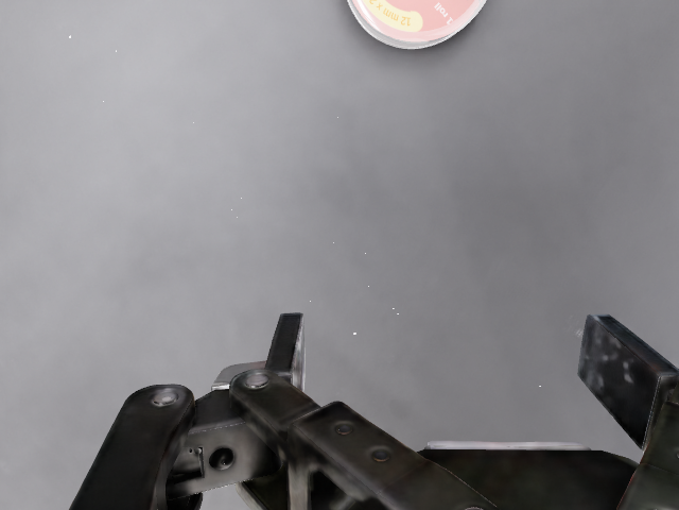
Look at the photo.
The camera depth at pixel <537, 182> is 26 cm.
The camera depth at pixel <0, 496> is 29 cm.
The camera depth at pixel <641, 269> is 27 cm.
The camera depth at pixel <473, 430> is 30 cm.
The camera depth at pixel <264, 333> is 27 cm.
The camera depth at pixel <418, 55> is 24 cm.
The z-distance from the camera to pixel <188, 49> is 23 cm.
The estimated distance from pixel <0, 496> to pixel <264, 333> is 18 cm.
